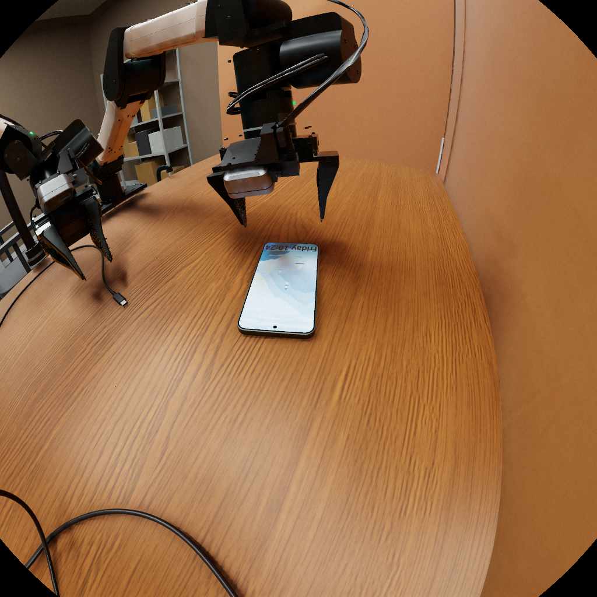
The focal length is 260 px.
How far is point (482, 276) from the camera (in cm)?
30.5
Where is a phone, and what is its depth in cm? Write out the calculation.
Pixel: (273, 308)
Edges: (248, 288), (317, 291)
Size in the image = √((317 − 248)² + (291 − 288)²) = 69 px
Physical size ≈ 7.6 cm
Distance from the camera = focal length × physical size ÷ size in the image = 260 × 7.6 ÷ 69 = 28.6 cm
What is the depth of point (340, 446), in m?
0.170
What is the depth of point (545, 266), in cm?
15.5
